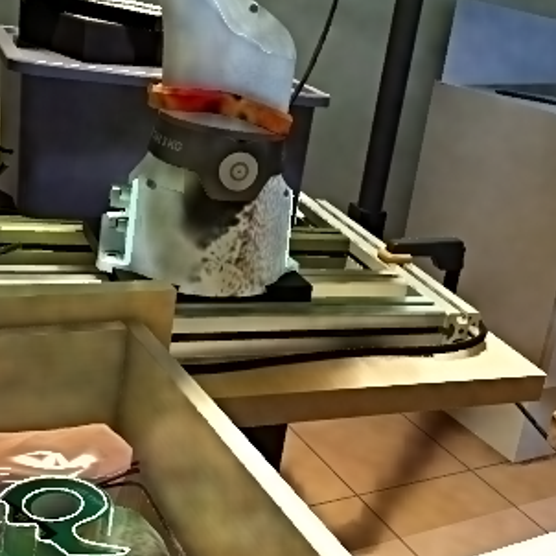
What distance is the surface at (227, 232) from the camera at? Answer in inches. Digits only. 29
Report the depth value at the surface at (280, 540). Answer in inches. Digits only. 15
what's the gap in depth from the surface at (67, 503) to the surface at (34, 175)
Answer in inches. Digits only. 15
